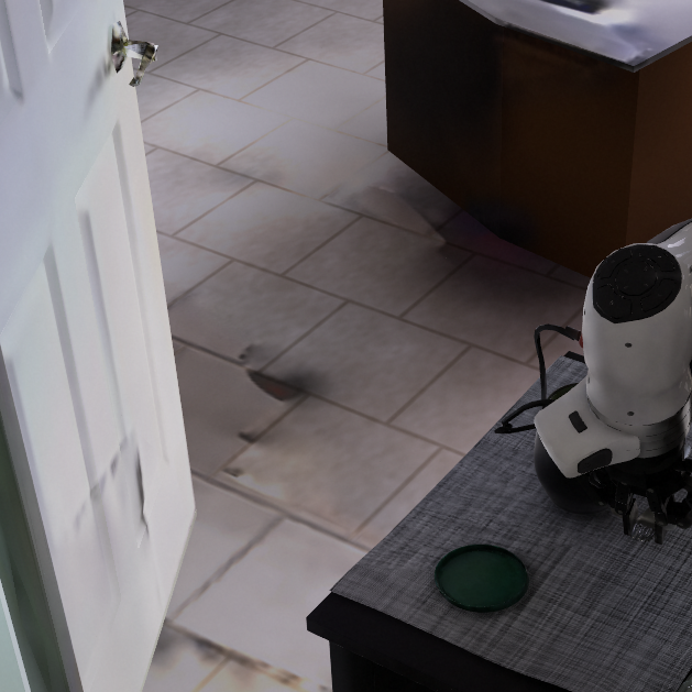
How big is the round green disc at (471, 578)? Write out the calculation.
Physical span ≈ 8.9 cm
Edges: (434, 578), (528, 578)
Apparent span = 528 - 434 = 94 px
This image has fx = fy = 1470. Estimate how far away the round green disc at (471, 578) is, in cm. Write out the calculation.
Distance from the camera = focal length × physical span / apparent span = 1470 × 8.9 / 94 = 139.2 cm
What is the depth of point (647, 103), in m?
2.913
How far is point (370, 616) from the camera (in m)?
1.356
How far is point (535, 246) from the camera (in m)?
3.255
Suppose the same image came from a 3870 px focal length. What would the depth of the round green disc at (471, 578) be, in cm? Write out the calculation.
Distance from the camera = focal length × physical span / apparent span = 3870 × 8.9 / 94 = 366.4 cm
